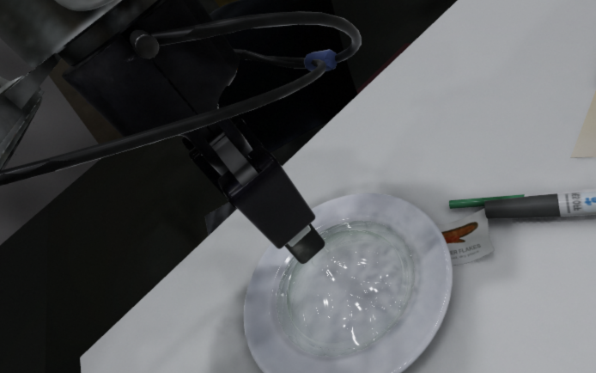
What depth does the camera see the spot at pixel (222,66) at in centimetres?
Judging by eye, the spot at pixel (222,66) is 18.3 centimeters from the camera.

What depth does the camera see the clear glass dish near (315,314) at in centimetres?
Judging by eye, the clear glass dish near (315,314) is 29.1 centimeters from the camera.

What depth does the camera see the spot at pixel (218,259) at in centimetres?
Judging by eye, the spot at pixel (218,259) is 44.4 centimeters from the camera.

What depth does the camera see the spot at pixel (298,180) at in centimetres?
Judging by eye, the spot at pixel (298,180) is 47.1 centimeters from the camera.

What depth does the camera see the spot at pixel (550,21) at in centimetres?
Judging by eye, the spot at pixel (550,21) is 43.0 centimeters from the camera.

